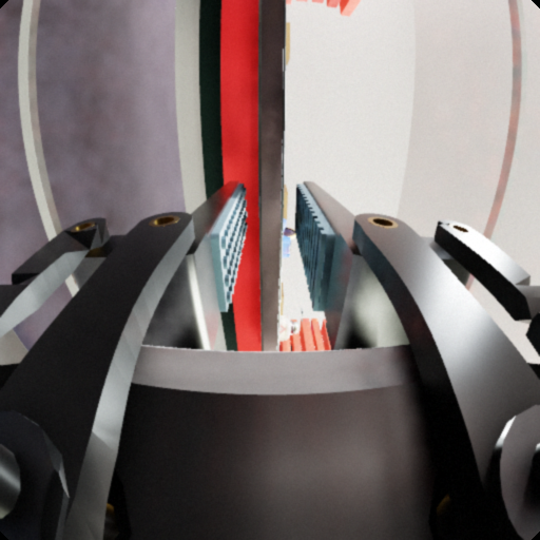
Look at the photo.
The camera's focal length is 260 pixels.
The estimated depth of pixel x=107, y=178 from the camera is 1.021 m.
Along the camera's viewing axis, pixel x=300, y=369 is 0.024 m out.
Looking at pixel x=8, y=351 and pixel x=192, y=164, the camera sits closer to pixel x=192, y=164.
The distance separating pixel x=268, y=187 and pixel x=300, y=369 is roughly 0.082 m.
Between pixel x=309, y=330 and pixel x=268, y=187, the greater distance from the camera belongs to pixel x=309, y=330.
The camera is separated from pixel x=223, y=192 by 0.087 m.
